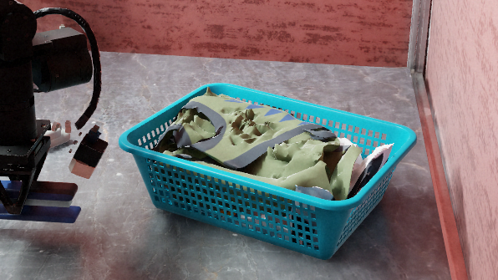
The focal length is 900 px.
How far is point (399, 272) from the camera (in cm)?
113.0
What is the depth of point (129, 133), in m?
1.218
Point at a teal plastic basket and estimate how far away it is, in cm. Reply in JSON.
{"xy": [328, 226], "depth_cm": 110.4}
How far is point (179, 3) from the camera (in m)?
1.826
